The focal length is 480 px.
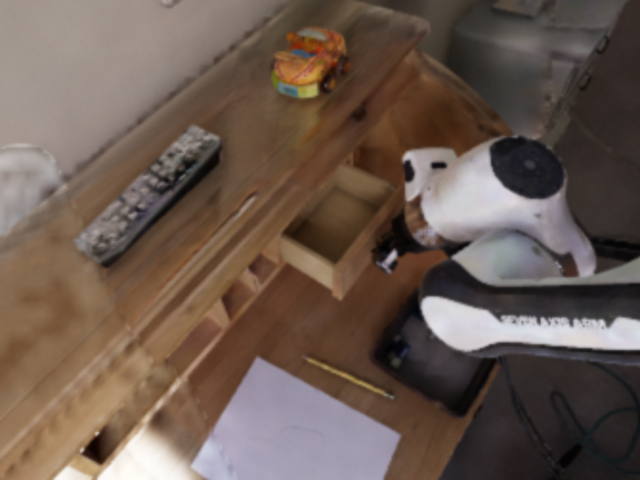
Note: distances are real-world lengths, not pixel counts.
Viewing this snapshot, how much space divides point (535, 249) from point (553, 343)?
11.1 cm

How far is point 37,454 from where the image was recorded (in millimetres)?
457

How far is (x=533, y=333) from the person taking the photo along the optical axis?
0.417 meters

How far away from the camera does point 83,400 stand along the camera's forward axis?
1.590 ft

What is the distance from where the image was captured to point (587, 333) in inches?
14.92

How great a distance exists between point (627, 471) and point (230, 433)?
4.064 feet

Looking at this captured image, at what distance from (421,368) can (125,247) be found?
1.892ft

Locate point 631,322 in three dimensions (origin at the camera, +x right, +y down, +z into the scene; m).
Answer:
(0.201, 0.053, 0.351)

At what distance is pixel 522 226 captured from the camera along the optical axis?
0.499 m

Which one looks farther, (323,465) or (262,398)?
(262,398)

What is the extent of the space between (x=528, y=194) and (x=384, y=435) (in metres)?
0.518

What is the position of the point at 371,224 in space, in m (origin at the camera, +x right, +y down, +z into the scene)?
(0.076, -0.025, 0.775)

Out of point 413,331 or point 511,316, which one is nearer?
point 511,316

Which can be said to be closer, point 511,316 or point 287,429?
point 511,316

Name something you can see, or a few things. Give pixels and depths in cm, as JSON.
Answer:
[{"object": "orange toy car", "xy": [287, 75], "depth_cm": 64.4}, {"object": "electronic input accessory", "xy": [192, 144], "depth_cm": 59.0}, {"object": "black tray", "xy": [440, 371], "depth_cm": 88.2}]

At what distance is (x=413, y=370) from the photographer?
88.4cm

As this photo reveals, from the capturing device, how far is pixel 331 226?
2.831 feet

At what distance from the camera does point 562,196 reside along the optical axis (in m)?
0.478
